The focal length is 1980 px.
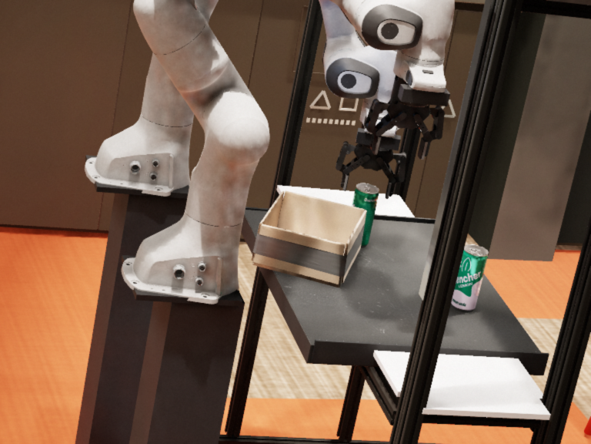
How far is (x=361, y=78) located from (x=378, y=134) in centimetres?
39.3

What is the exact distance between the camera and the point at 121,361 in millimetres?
4282

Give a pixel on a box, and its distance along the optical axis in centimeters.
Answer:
(289, 242), 403.4 centimeters

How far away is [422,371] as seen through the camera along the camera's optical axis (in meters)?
3.599

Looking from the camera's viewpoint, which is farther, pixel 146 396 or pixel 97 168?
pixel 97 168

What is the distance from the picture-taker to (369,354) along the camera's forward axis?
12.535 ft

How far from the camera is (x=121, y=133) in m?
4.149

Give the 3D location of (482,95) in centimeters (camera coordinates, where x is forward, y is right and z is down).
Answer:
(340.1, 32.2, -21.8)

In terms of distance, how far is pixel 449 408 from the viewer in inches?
143.78

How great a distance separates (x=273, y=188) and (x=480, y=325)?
744 mm

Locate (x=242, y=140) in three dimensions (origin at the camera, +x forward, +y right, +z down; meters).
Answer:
(3.516, -0.095, -0.144)

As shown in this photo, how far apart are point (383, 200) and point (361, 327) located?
2.310 ft

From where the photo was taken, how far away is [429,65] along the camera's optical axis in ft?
11.915

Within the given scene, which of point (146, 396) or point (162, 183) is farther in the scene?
point (162, 183)

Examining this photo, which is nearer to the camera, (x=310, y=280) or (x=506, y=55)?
(x=506, y=55)

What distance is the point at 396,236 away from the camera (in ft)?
14.315

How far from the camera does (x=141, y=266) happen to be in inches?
145.01

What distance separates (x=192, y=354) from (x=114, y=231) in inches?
23.15
